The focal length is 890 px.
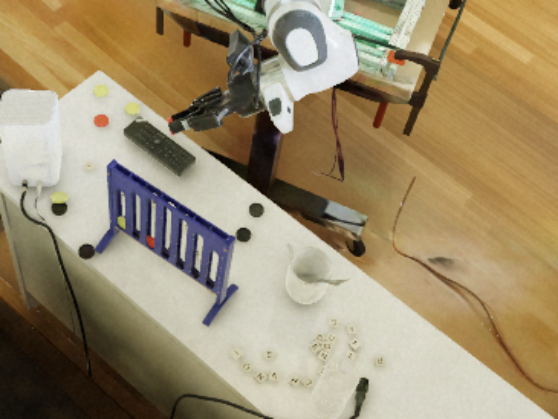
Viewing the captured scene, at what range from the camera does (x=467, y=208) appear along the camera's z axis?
2.653m

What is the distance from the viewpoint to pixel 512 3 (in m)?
3.150

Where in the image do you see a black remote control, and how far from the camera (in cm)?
(173, 150), 184.3 cm

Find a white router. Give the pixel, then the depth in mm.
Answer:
[26, 129], 1615 mm

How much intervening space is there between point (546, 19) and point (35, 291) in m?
2.010

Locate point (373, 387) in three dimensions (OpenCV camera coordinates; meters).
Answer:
(0.175, 0.329, 1.652)

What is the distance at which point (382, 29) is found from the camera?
193.8cm

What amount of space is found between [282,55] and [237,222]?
43.2cm

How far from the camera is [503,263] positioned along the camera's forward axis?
256.5 cm

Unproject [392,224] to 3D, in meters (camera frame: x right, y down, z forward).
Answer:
(0.329, 0.042, 2.591)

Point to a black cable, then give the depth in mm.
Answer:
(363, 389), 1620 mm

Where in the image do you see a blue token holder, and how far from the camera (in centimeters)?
(201,227), 150.3 centimeters

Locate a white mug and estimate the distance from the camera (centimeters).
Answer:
[317,262], 171.3 centimeters

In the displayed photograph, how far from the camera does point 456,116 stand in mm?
2839

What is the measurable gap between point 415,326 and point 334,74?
0.531 metres

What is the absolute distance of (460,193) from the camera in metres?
2.680

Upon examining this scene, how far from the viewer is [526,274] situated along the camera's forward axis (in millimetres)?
2555

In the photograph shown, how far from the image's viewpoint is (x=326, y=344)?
1.679 meters
